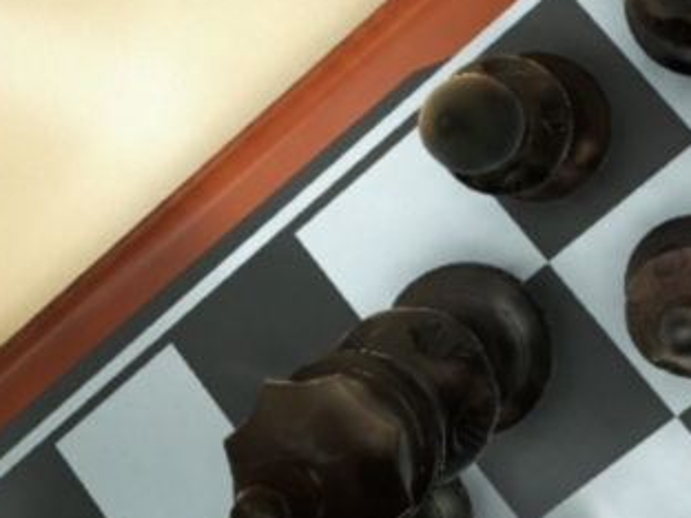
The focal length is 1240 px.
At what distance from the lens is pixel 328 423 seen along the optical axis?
16.4cm

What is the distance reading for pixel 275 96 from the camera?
0.969 feet

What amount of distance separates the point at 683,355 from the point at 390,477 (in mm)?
52

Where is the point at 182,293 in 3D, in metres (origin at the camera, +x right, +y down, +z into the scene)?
(-0.037, 0.008, 0.286)

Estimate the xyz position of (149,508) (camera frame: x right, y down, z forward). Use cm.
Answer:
(-4.5, 5.7, 29.4)

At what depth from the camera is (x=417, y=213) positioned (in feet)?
0.878

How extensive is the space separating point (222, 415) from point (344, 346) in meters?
0.077

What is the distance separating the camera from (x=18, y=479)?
30.4 centimetres

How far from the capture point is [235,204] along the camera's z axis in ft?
0.920

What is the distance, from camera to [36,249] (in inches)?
12.56

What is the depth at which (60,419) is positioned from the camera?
11.77 inches

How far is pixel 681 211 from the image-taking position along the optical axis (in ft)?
0.824

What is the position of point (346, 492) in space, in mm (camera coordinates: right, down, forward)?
(0, 30, 163)

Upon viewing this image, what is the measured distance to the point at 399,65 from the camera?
0.266 meters
